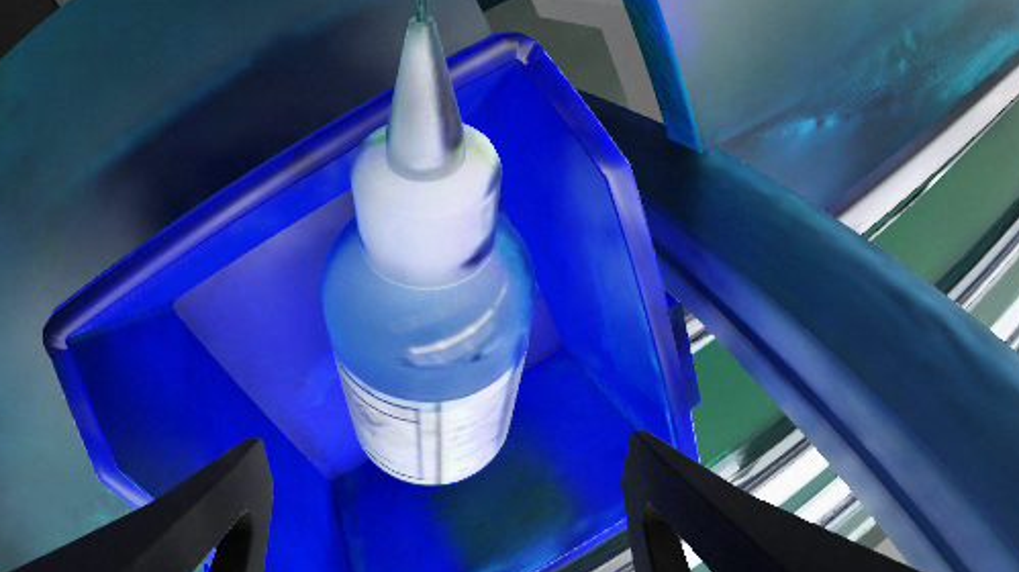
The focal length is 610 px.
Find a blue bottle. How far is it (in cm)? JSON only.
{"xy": [460, 376], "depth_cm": 14.4}
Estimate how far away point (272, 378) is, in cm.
22.4
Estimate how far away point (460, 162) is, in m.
0.120
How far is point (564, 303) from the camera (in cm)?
21.7
